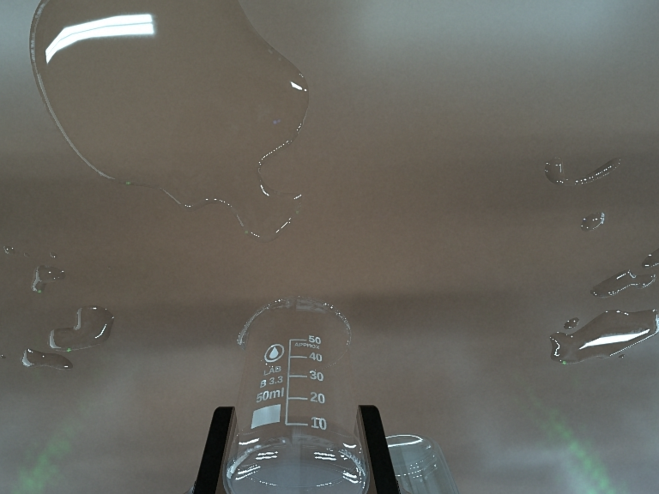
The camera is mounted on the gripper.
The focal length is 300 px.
> What's the range from the camera to the small clear glass at (267, 445)? Round it. Reply in plain English.
It's 8 centimeters away.
> Could you estimate how far the surface at (93, 37) is from the camera? Round it. Reply in plain English.
It's 9 centimeters away.
> Compute the depth of the surface at (172, 481) in camera coordinates. Round it. Reply in plain English.
Depth: 26 centimeters.
> How far off is the surface at (633, 412) from whoever took this picture? Round it. Reply in plain English.
Depth: 27 centimeters.
> Is the surface at (623, 208) less than 30 centimeters out from the lens? Yes or no?
yes
> Checking: how far is the surface at (633, 412) from the surface at (623, 208)? Round it. Reply in plain English.
21 centimeters or so.
> does the surface at (73, 27) sit further than 20 centimeters away from the lens
Yes or no?
no
